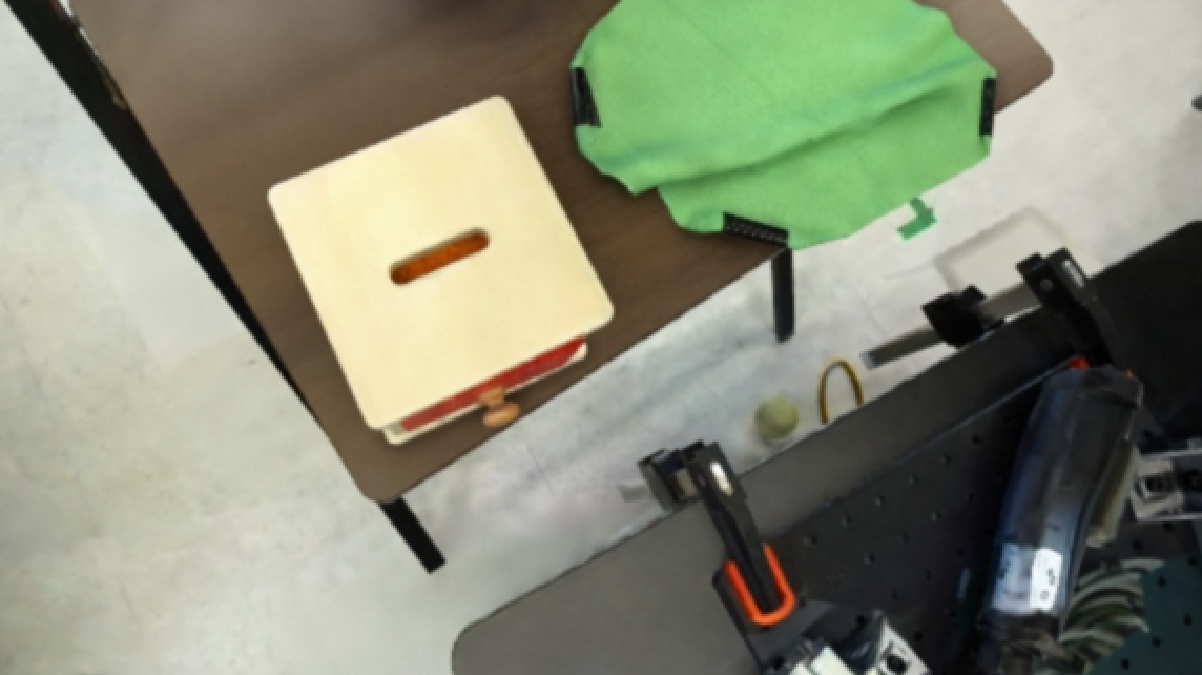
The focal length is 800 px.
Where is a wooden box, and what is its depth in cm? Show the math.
Pixel: (492, 177)
Endpoints: (388, 139), (512, 418)
Apparent size = √((512 − 388)² + (418 − 139)²) = 305 px
Physical size ≈ 17.8 cm
Depth = focal length × physical size / apparent size = 800 × 17.8 / 305 = 46.7 cm
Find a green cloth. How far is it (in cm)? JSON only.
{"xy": [839, 116], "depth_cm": 59.6}
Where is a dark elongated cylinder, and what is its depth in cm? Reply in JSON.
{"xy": [1087, 442], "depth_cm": 45.2}
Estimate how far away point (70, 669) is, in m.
1.11
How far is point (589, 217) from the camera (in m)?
0.58
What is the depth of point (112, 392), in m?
1.21
